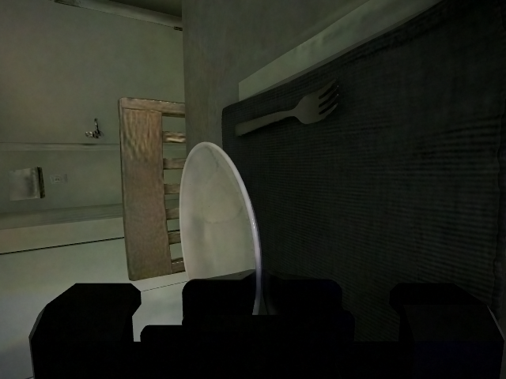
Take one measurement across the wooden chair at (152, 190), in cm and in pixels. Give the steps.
Physical size ≈ 41.6 cm
Opposite edges: (150, 99), (155, 277)
Size in pixels = sqrt((155 - 150)^2 + (277 - 99)^2) = 178 px
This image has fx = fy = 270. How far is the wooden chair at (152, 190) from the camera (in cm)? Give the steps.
Distance from the camera = focal length * physical size / size in pixels = 270 * 41.6 / 178 = 63.1 cm
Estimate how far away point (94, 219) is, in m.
1.62
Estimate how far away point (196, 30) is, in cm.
48.9
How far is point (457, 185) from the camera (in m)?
0.14
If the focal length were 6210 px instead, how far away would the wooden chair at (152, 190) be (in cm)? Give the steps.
Distance from the camera = focal length * physical size / size in pixels = 6210 * 41.6 / 178 = 1451.3 cm
